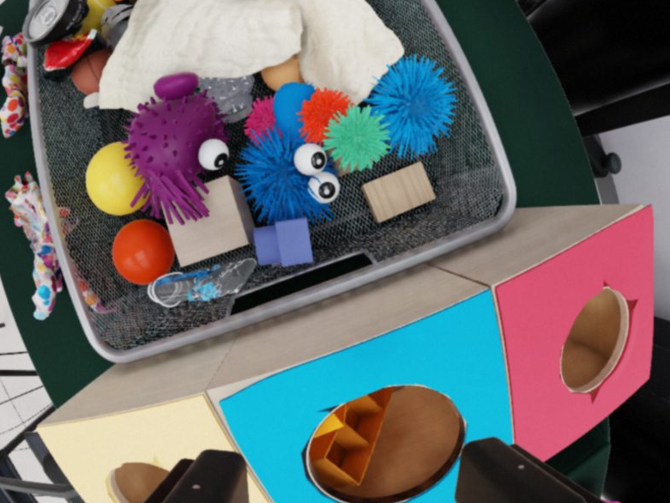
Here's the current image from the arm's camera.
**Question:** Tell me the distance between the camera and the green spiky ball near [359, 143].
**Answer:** Roughly 0.192m

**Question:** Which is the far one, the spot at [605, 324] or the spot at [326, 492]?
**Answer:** The spot at [605, 324]

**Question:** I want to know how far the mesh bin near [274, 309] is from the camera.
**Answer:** Roughly 0.196m

